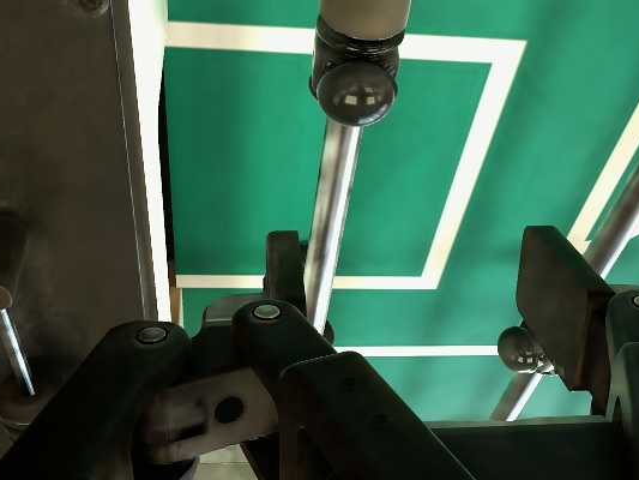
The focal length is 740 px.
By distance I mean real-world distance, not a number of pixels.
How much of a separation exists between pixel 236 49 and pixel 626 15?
0.637 ft

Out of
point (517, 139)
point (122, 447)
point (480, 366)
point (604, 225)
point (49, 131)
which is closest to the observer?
point (122, 447)

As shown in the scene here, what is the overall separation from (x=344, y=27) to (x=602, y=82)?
0.660 feet

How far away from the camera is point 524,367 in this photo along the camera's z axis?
0.427 metres

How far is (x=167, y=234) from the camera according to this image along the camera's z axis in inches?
18.24

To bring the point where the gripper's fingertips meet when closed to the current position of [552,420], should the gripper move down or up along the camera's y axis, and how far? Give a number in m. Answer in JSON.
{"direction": "down", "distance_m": 0.021}

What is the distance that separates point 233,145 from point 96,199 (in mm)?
143

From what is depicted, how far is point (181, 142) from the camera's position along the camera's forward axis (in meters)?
0.407

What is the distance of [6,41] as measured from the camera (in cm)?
22.5

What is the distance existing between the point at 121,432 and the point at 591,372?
86mm

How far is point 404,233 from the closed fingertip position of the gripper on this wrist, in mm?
305

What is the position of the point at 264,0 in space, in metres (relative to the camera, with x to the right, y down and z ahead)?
(-0.026, -0.112, 0.346)

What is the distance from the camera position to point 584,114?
41.3 centimetres

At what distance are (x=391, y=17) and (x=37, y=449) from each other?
0.658 ft

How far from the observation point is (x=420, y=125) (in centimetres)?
41.0

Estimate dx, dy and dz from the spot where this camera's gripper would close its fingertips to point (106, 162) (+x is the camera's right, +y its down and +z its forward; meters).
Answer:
(-0.097, -0.032, 0.090)

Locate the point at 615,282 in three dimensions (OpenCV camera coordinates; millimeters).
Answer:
(216, 31, 537)

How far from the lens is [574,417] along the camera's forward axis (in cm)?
10.4

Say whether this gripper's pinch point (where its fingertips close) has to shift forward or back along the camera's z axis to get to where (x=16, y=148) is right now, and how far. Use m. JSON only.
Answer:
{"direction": "forward", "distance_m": 0.082}

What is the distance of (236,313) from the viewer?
12.4 centimetres

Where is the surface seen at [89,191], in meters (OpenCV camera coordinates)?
(-0.085, -0.018, 0.275)

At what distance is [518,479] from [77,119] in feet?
0.668

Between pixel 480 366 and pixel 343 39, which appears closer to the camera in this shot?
pixel 343 39

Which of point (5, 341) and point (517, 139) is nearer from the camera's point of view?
point (5, 341)

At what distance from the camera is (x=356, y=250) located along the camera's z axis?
1.598 ft

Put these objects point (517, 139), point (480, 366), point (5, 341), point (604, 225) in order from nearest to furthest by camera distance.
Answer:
point (5, 341) → point (604, 225) → point (517, 139) → point (480, 366)

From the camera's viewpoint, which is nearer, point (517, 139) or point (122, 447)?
point (122, 447)
